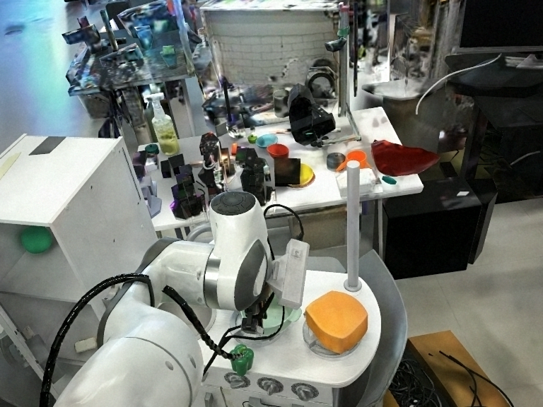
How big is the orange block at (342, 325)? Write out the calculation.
True size ~ 12.1 cm
Edge pixels: (321, 296), (356, 343)
Apparent size = sqrt((356 - 321)**2 + (343 - 296)**2) = 59 px
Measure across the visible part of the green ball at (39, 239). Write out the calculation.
True size ~ 6.5 cm
Edge pixels: (21, 239), (51, 239)
Apparent size = 51 - 21 = 30 px
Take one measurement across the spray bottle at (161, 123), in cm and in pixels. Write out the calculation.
True size ~ 28.4 cm
Edge pixels: (152, 94), (172, 154)
Apparent size = sqrt((172 - 152)**2 + (154 - 94)**2) = 63 px
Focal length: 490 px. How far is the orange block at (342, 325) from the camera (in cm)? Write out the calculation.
Depth = focal length * true size / apparent size = 490 * 12.1 / 59 = 100.5 cm
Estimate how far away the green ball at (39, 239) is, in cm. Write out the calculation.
Depth = focal length * true size / apparent size = 490 * 6.5 / 30 = 106.2 cm
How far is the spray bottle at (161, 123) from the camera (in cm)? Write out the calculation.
Depth = focal length * true size / apparent size = 490 * 28.4 / 63 = 220.9 cm
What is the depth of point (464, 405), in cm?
151.6
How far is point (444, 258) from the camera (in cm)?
223.5
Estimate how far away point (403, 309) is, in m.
1.246
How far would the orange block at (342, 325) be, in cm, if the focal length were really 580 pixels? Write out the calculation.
Depth = focal length * true size / apparent size = 580 * 12.1 / 59 = 118.9 cm
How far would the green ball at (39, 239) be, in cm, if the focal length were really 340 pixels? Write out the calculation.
Depth = focal length * true size / apparent size = 340 * 6.5 / 30 = 73.7 cm
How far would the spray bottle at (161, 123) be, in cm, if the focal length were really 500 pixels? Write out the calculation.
Depth = focal length * true size / apparent size = 500 * 28.4 / 63 = 225.4 cm
